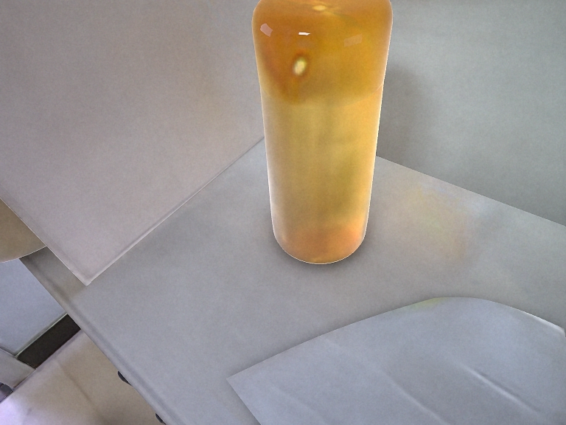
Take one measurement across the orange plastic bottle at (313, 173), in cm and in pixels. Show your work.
True size ≈ 7.1 cm
Edges: (268, 176), (373, 171)
Apparent size = √((373 - 268)² + (176 - 171)²) = 105 px
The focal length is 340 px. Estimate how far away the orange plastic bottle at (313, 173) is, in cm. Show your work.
Distance = focal length · true size / apparent size = 340 · 7.1 / 105 = 23.0 cm
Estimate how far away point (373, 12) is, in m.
0.151
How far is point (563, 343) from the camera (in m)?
0.220
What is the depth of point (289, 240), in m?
0.264
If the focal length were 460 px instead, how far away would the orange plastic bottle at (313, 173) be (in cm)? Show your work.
Distance = focal length · true size / apparent size = 460 · 7.1 / 105 = 31.1 cm
